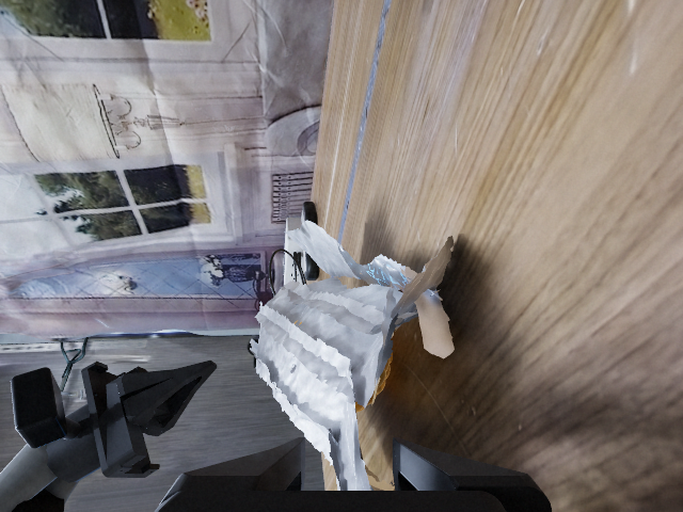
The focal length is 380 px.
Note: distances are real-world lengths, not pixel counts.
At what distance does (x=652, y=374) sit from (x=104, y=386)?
0.41m

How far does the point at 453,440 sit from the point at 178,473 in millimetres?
1788

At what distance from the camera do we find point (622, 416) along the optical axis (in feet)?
0.36

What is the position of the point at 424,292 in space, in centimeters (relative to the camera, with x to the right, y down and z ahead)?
(4.6, 2.1, 21.1)

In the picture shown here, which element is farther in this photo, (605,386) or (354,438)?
(354,438)

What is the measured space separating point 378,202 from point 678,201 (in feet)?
0.81

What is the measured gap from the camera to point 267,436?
1.76m

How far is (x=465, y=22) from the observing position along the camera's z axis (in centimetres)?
19.3

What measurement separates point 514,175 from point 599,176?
0.04 metres

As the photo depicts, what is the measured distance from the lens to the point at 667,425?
0.10 meters

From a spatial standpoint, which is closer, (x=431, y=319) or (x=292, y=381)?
(x=431, y=319)

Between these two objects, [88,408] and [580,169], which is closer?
[580,169]

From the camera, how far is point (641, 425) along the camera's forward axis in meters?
0.10

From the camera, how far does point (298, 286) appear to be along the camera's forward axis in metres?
0.34

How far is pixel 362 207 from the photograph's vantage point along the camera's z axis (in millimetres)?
384

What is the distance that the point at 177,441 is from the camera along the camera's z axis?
1685 millimetres

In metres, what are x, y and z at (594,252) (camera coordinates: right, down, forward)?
(0.079, -0.001, 0.118)
